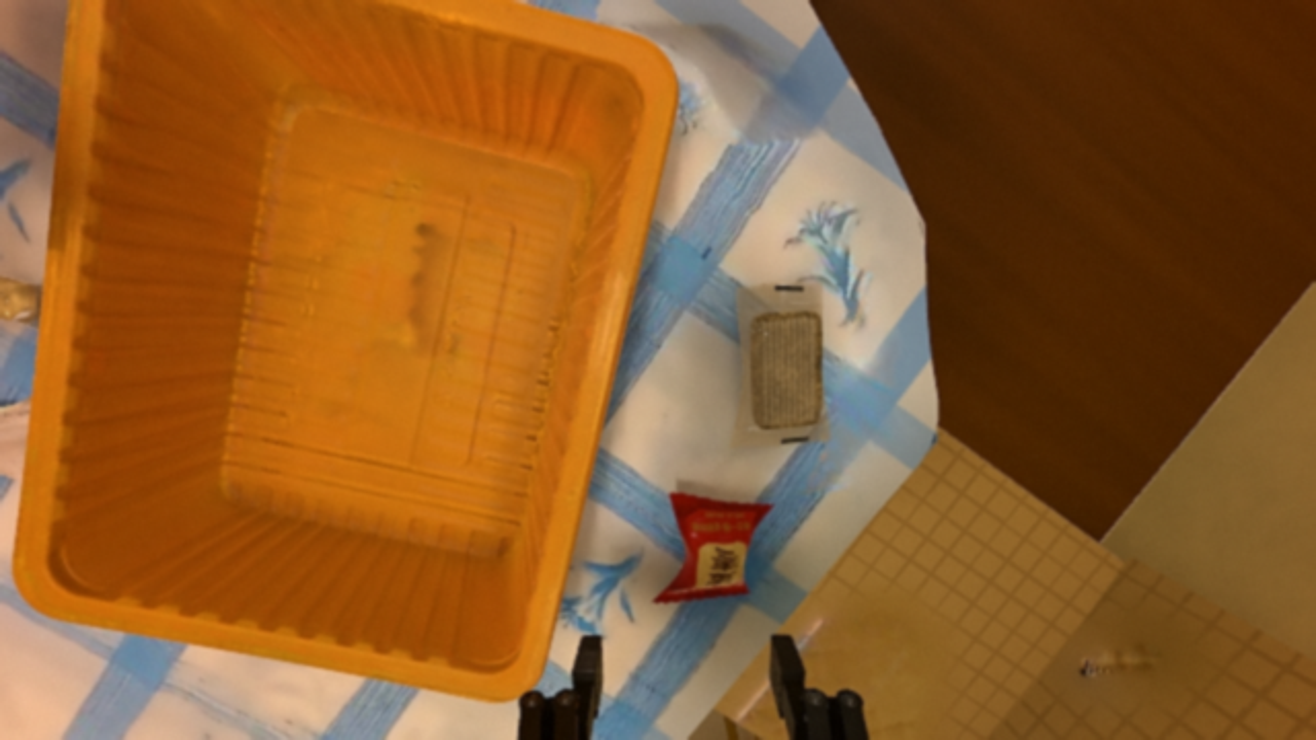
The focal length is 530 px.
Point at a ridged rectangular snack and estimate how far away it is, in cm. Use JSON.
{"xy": [770, 364], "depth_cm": 26.0}
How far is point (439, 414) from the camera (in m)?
0.273
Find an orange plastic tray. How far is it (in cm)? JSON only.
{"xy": [340, 399], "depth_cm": 27.0}
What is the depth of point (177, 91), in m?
0.213
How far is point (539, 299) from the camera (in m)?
0.268
